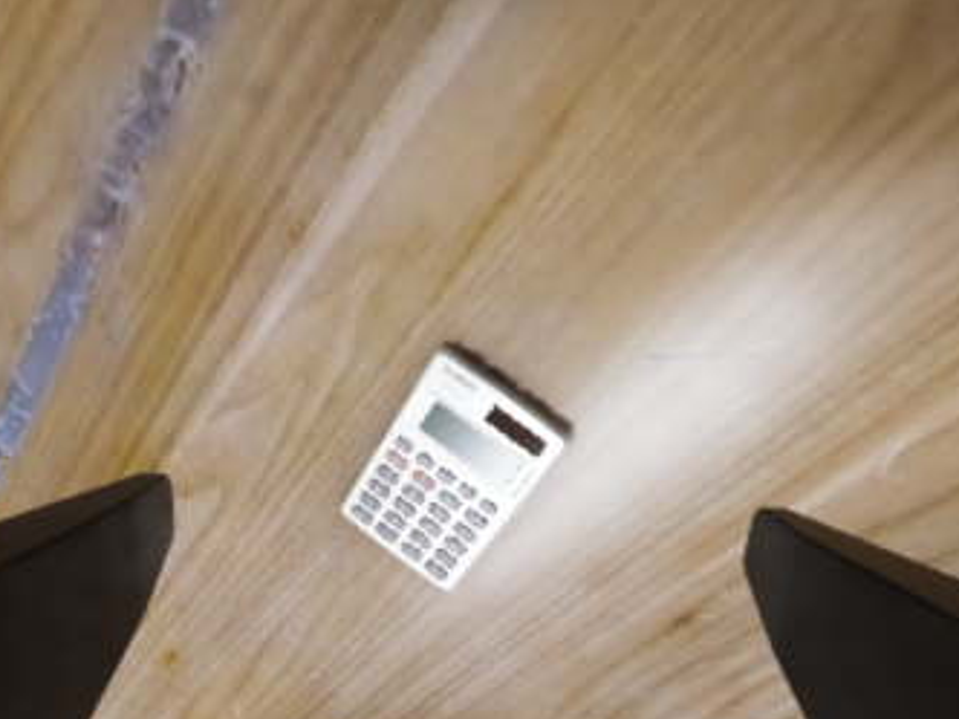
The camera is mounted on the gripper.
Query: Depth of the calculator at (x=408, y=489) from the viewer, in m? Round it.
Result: 0.29 m
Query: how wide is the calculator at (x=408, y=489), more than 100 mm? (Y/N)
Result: N
